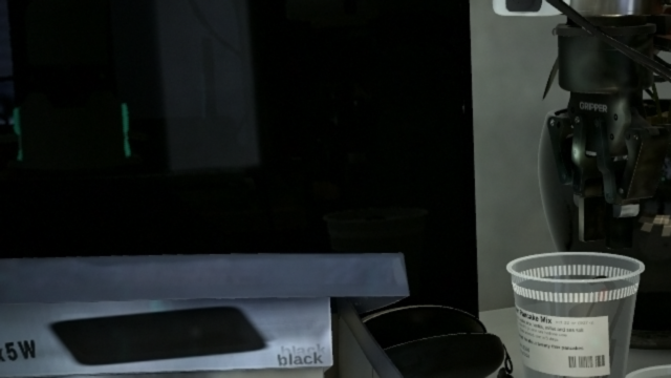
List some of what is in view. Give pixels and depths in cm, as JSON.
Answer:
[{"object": "clear plastic container", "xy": [558, 297], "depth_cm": 119.0}]

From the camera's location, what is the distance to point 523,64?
1.721m

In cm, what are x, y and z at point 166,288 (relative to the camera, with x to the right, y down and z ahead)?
(-11.6, 6.8, 99.7)

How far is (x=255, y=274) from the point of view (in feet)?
3.328

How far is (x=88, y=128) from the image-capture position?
1.254m

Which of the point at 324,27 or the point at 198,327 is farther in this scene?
the point at 324,27

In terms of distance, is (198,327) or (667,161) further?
(667,161)

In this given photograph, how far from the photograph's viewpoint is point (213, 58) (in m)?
1.293

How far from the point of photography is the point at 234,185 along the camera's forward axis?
4.307 feet

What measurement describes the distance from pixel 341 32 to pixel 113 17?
0.704 feet

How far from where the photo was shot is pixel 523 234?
68.96 inches

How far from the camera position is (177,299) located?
3.348 feet

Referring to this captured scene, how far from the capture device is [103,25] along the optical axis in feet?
4.101

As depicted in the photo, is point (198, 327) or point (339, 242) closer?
point (198, 327)

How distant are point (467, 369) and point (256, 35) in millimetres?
357

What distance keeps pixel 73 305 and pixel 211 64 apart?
34.4 cm

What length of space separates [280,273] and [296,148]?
32.9 cm

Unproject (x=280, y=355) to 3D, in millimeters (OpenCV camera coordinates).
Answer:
(-38, 116, 1017)
